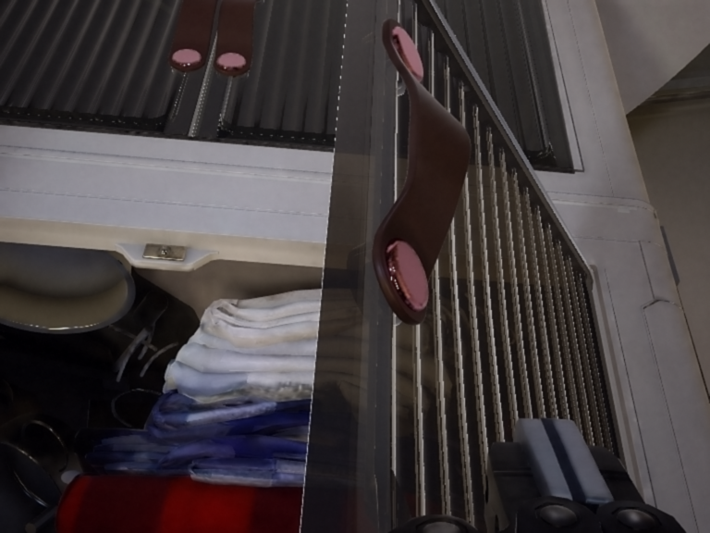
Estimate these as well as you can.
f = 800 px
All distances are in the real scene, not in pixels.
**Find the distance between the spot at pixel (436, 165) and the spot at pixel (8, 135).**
The real-world distance between the spot at pixel (436, 165) and the spot at pixel (8, 135) is approximately 0.289 metres.

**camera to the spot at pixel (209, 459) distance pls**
The image puts the spot at pixel (209, 459) at a depth of 0.375 metres.

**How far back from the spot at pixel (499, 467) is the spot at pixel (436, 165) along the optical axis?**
How much farther the spot at pixel (436, 165) is than the spot at pixel (499, 467) from the camera: 0.025 metres.

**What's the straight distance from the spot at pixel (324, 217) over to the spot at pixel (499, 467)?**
A string stretched from the spot at pixel (324, 217) to the spot at pixel (499, 467) would measure 0.234 metres.

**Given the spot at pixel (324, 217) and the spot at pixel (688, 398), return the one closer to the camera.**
The nearer to the camera, of the spot at pixel (324, 217) and the spot at pixel (688, 398), is the spot at pixel (688, 398).

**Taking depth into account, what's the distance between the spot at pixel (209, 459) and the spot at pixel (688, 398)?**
Measured in 3D, the distance from the spot at pixel (209, 459) to the spot at pixel (688, 398) is 0.213 metres.

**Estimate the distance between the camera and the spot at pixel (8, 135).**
The spot at pixel (8, 135) has a depth from the camera of 0.388 metres.

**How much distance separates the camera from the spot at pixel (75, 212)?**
The image puts the spot at pixel (75, 212) at a depth of 0.358 metres.

